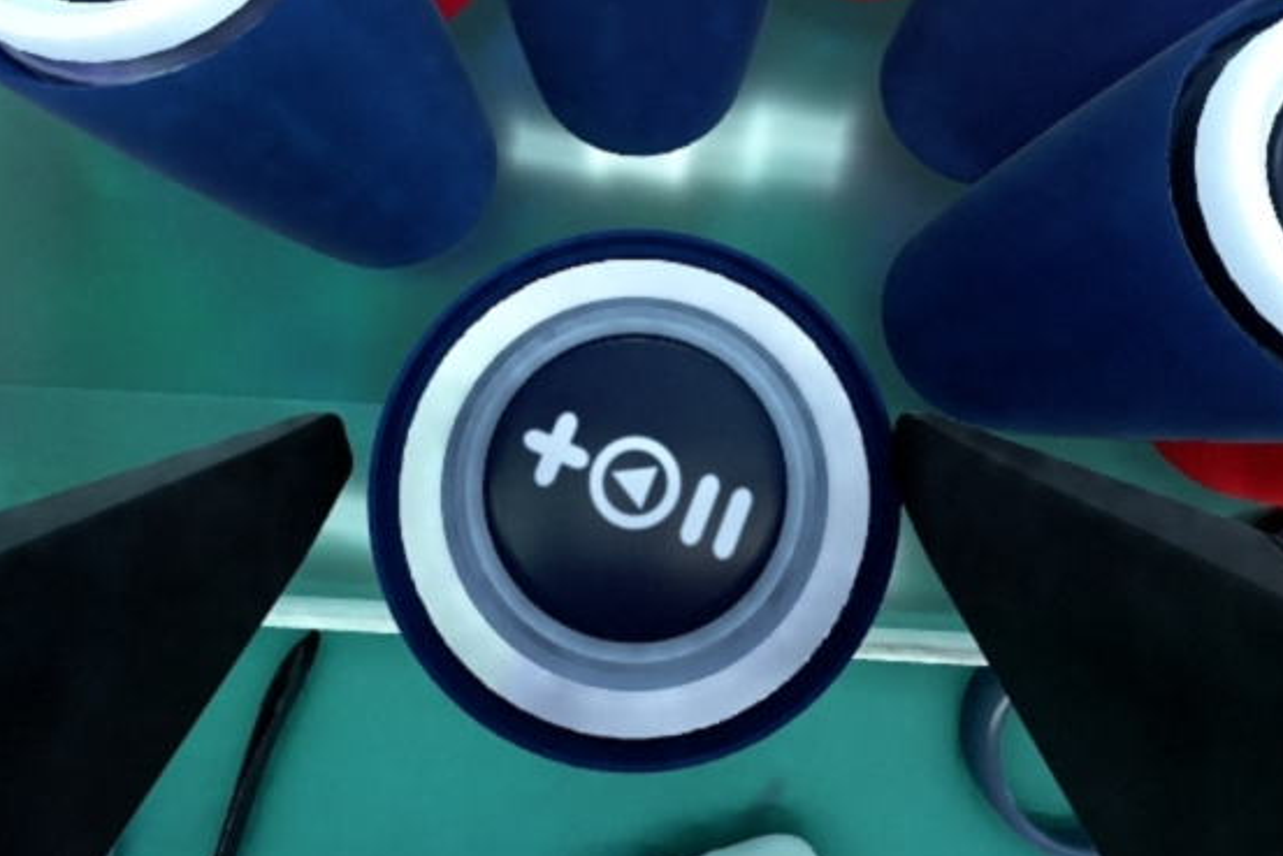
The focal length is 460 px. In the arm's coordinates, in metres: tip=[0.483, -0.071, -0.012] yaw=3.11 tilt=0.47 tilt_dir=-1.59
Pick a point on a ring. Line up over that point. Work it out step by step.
Ring: pixel (1077, 847)
Going straight down, the gripper lands at: (623, 437)
Error right in the picture ≈ 0.161 m
Error up in the picture ≈ -0.156 m
Picture right, in the arm's axes = (cos(yaw), sin(yaw)) = (cos(3.11), sin(3.11)) = (-1.000, 0.032)
Picture up, in the arm's axes = (-sin(yaw), cos(yaw)) = (-0.032, -1.000)
Move = error right · picture right + error up · picture up = 0.161 · (-1.000, 0.032) + (-0.156) · (-0.032, -1.000) = (-0.156, 0.161) m
New position = tip + move = (0.483, -0.071) + (-0.156, 0.161) = (0.327, 0.090) m
Distance to move = √((-0.156)² + 0.161²) = 0.224 m
Already lined up (within 0.02 m)? 0.224 ≥ 0.02, so no
